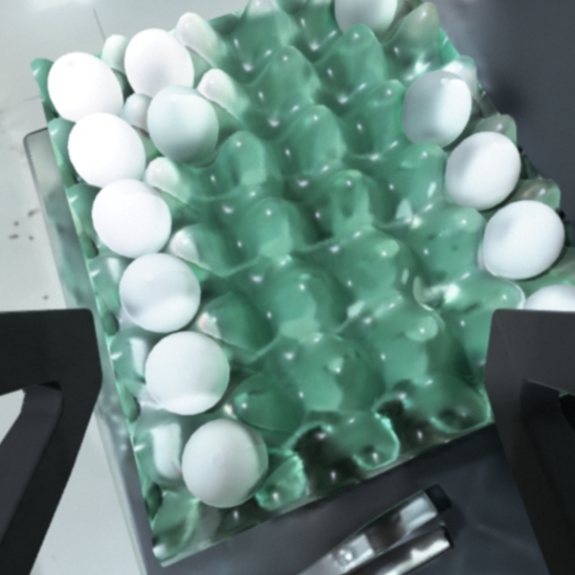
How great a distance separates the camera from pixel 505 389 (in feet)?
0.269

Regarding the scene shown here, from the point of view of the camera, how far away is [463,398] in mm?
265

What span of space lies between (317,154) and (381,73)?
84 millimetres

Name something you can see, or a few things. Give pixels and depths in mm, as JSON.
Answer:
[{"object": "egg", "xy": [138, 225], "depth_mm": 292}, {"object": "metal utensil", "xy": [353, 551], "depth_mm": 312}]

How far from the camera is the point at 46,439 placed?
0.075 meters

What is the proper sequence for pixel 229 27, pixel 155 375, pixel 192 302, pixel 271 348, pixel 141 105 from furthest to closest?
pixel 229 27, pixel 141 105, pixel 271 348, pixel 192 302, pixel 155 375

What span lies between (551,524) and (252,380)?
224 millimetres

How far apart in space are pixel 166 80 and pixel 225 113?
41 mm

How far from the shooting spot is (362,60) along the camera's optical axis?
13.98 inches

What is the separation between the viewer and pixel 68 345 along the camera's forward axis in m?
0.080

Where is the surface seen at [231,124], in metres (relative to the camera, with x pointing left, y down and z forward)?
(0.036, -0.107, 0.352)

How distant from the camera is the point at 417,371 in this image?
11.40 inches

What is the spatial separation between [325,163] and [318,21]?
116 millimetres

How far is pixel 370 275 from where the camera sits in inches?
11.82

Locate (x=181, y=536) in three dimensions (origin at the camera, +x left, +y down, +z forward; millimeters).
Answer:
(49, 115, 244)

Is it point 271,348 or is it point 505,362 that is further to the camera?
point 271,348

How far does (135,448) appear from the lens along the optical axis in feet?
0.843

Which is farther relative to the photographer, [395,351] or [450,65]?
[450,65]
